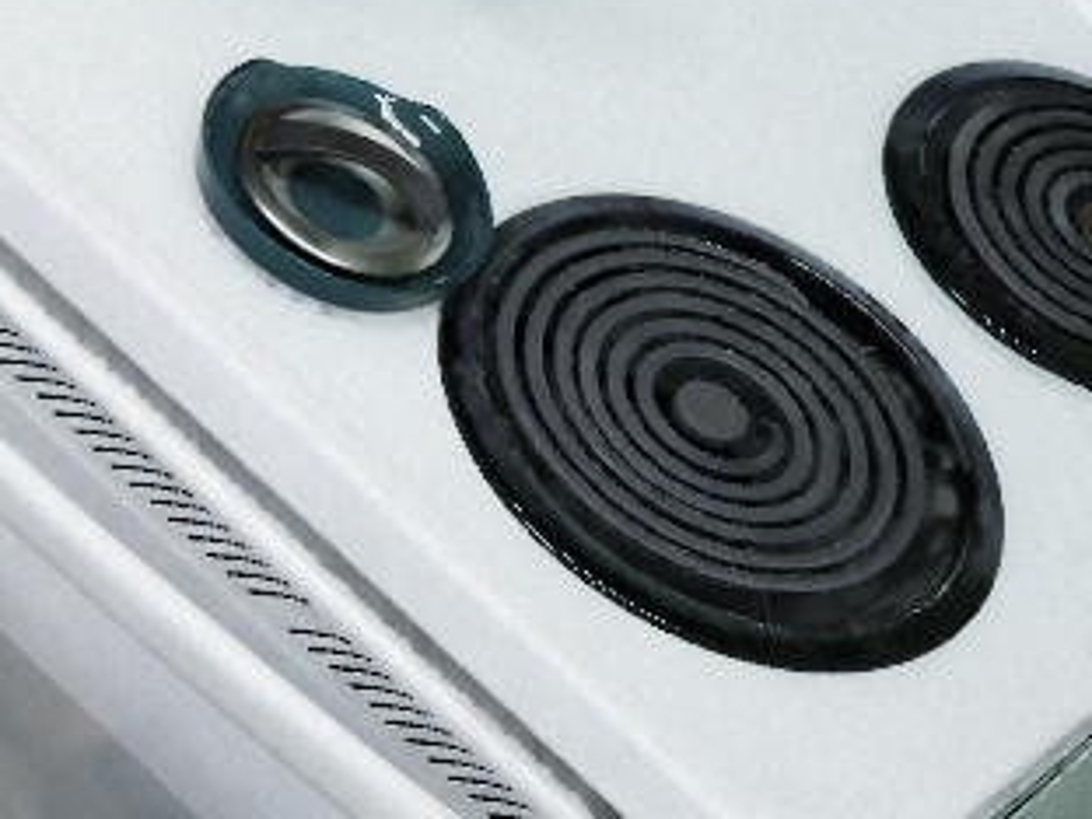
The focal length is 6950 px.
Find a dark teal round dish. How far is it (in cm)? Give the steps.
Location: (397, 113)
Opposite edges: (196, 134), (487, 248)
Size in the image = sqrt((487 - 196)^2 + (248 - 134)^2) = 313 px
True size ≈ 12.8 cm
Distance from the camera = focal length * true size / size in the image = 6950 * 12.8 / 313 = 284.2 cm
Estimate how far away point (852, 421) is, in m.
2.80
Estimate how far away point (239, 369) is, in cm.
270.4
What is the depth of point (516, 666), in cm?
266.4
